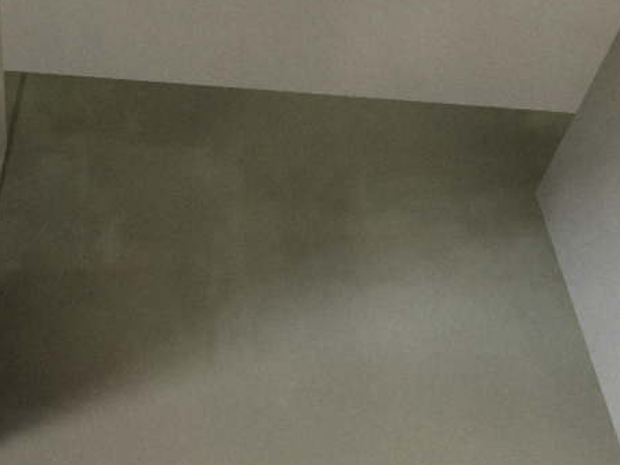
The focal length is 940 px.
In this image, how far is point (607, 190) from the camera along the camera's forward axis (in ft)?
4.003

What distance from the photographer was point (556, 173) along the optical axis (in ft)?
4.477

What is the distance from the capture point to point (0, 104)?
3.909 ft

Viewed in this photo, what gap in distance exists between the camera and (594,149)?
1262mm

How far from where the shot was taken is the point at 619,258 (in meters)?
1.174

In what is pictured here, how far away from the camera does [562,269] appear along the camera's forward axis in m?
1.319

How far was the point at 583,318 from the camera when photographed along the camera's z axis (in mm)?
1245

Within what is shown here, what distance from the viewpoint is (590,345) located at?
4.004ft
